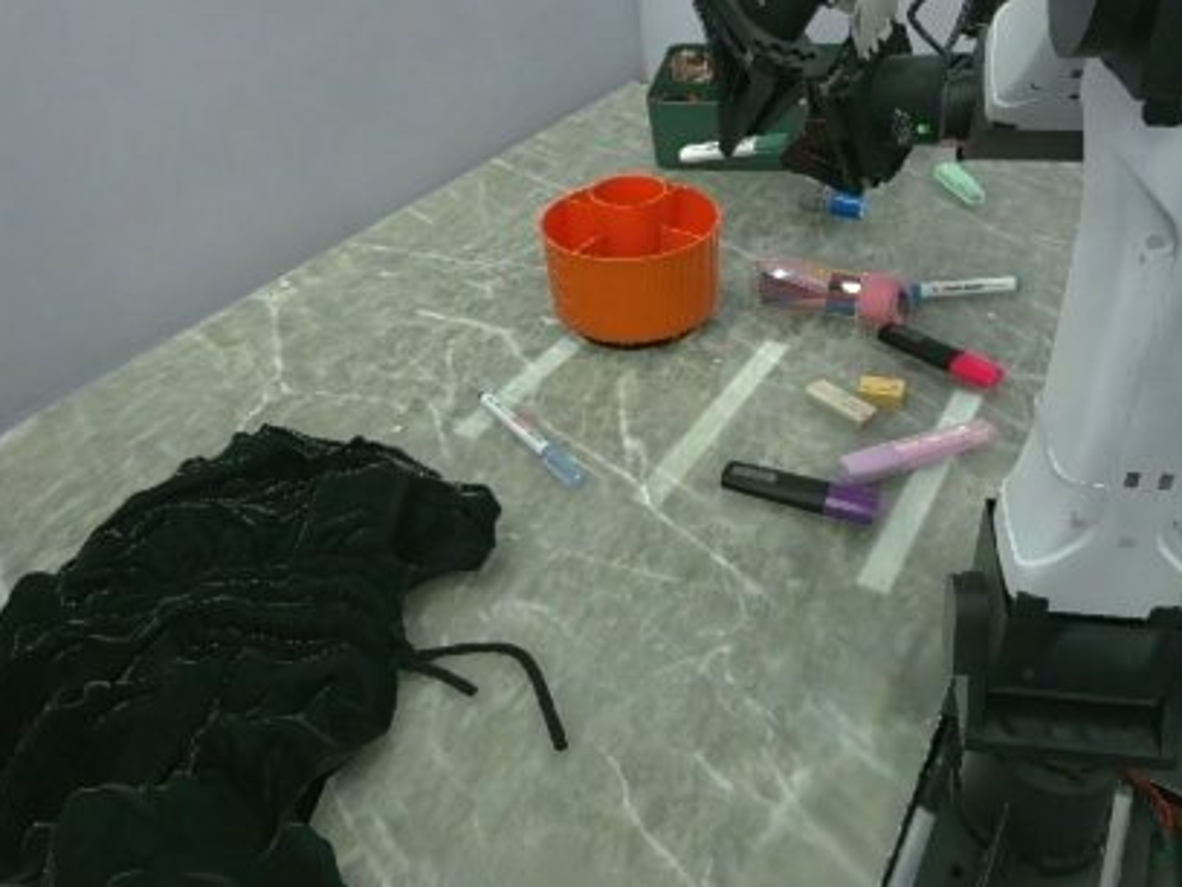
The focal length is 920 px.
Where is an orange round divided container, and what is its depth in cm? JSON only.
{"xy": [653, 233], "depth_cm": 74.5}
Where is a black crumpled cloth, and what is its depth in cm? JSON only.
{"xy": [163, 633], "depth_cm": 46.7}
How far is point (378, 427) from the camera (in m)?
0.70
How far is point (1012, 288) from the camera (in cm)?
82.2
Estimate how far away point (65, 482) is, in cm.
65.5
